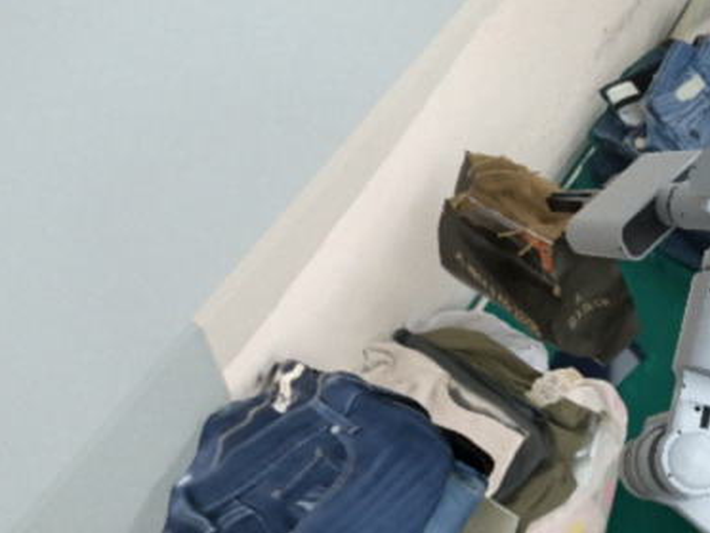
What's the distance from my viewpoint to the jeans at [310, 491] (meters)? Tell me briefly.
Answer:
Depth: 1.27 m.
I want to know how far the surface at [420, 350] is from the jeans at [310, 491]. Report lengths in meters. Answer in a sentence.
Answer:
The distance is about 0.48 m.
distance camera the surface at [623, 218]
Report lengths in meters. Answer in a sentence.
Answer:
The camera is 1.28 m from the surface at [623, 218].
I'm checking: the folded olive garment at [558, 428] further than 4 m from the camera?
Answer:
No.
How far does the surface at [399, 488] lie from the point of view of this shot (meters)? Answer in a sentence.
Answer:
Its depth is about 1.28 m.
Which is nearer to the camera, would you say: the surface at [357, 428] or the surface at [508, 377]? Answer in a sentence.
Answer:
It looks like the surface at [357, 428] is nearer.
